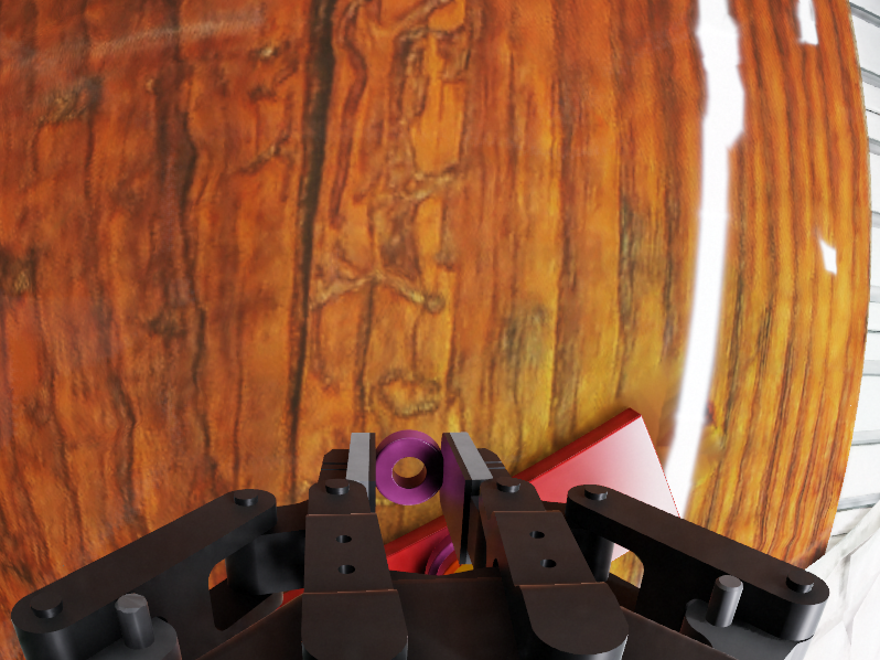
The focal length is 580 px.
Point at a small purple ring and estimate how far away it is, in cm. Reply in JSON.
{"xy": [426, 477], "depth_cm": 15.7}
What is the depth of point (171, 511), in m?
0.243
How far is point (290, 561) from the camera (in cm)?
11.1
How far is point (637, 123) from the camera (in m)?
0.208
